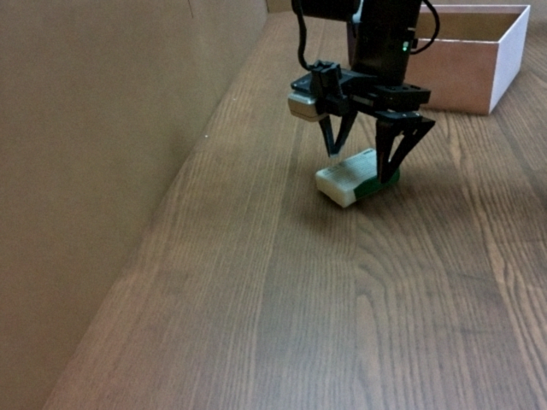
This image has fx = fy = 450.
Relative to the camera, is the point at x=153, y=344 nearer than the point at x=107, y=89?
Yep.
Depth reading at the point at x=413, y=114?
18.0 inches.
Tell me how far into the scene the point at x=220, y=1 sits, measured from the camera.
34.6 inches.
